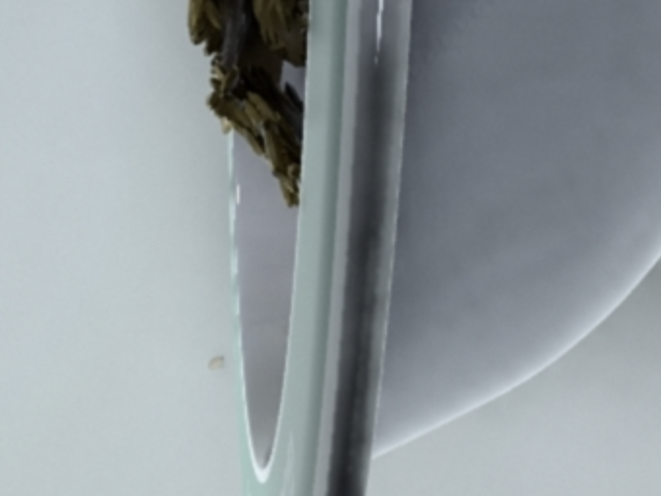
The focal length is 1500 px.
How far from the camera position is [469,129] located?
4.14 inches

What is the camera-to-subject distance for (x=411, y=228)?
0.353 feet

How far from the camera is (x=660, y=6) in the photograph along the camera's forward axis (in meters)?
0.110

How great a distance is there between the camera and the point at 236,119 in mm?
186

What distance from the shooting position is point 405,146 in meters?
0.103

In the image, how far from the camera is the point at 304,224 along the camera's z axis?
10.2 centimetres

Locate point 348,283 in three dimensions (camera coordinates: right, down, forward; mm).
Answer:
(1, 2, 85)

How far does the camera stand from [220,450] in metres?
0.242

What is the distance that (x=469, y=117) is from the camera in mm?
105

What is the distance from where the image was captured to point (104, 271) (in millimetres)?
257

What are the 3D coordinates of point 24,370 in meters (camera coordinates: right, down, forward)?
(-0.055, 0.022, 0.267)

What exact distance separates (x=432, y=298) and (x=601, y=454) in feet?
0.325

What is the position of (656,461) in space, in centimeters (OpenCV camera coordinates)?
(4.3, 2.8, 20.2)
